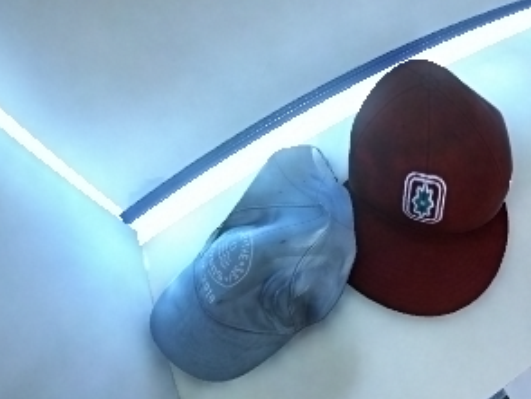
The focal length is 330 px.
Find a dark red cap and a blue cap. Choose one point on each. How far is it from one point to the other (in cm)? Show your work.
Dark red cap: pixel (434, 264), depth ≈ 26.9 cm
Blue cap: pixel (268, 246), depth ≈ 26.7 cm
Gap in the image plane ≈ 15.2 cm
Depth gap = 26.9 - 26.7 = 0.2 cm
Distance = sqrt(gap in the image plane^2 + depth gap^2) = sqrt(15.2^2 + 0.2^2) = 15.2 cm
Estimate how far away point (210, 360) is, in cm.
30.6
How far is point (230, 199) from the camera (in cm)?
41.2
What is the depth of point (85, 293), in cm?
28.0
